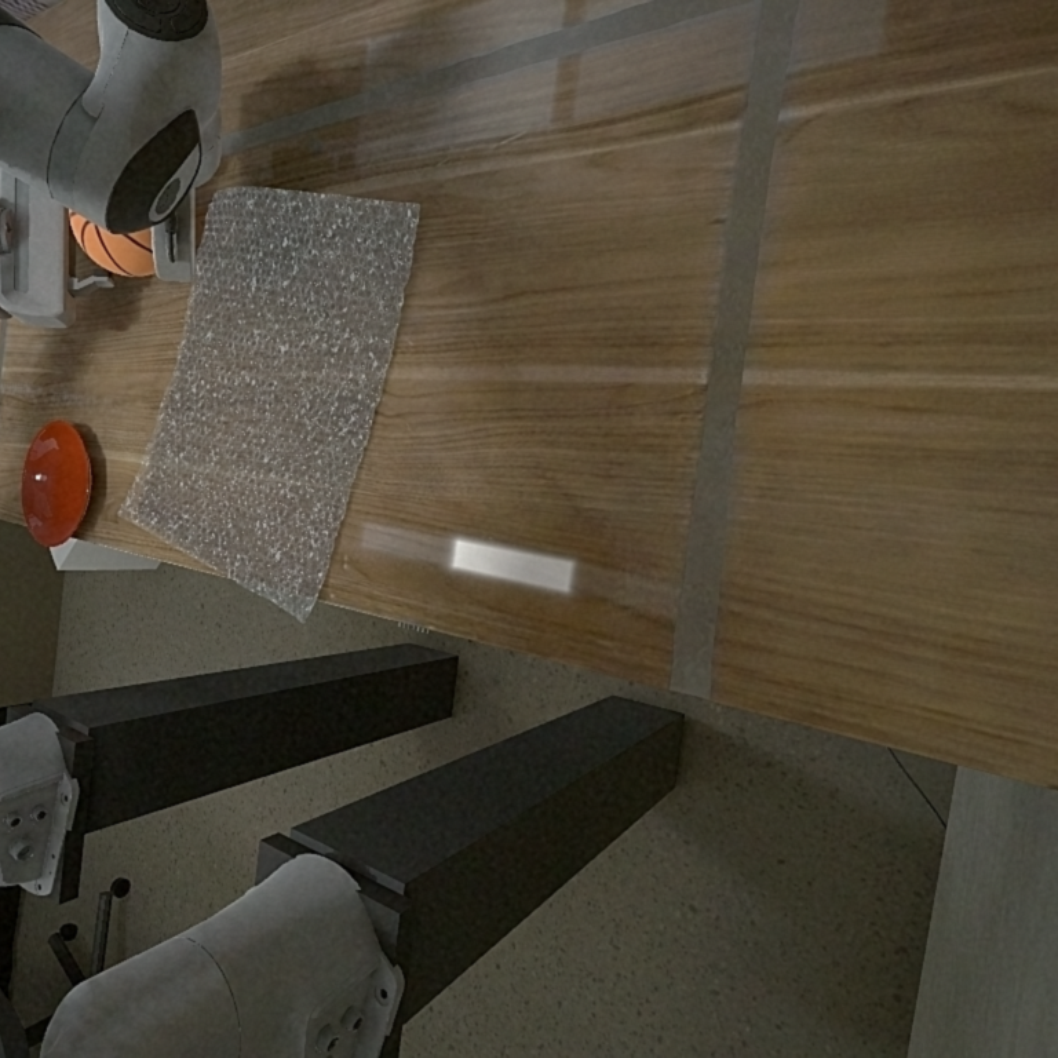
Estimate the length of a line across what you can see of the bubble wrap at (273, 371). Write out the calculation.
True size ~ 39.5 cm
Edges: (215, 570), (326, 194)
Size in the image = sqrt((326 - 215)**2 + (570 - 194)**2) = 392 px
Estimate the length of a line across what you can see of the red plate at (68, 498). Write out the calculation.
True size ~ 16.4 cm
Edges: (55, 420), (55, 546)
Size in the image = 546 - 420 = 126 px
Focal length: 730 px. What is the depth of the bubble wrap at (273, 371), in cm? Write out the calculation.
Depth = focal length * true size / size in the image = 730 * 39.5 / 392 = 73.6 cm
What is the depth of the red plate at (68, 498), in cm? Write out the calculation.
Depth = focal length * true size / size in the image = 730 * 16.4 / 126 = 95.0 cm
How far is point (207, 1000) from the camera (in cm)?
50.2
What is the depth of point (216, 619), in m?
2.100
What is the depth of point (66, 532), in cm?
93.6
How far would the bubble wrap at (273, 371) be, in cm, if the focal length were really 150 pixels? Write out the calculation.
Depth = focal length * true size / size in the image = 150 * 39.5 / 392 = 15.1 cm
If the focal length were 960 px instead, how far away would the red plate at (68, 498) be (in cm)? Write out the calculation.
Depth = focal length * true size / size in the image = 960 * 16.4 / 126 = 125.0 cm
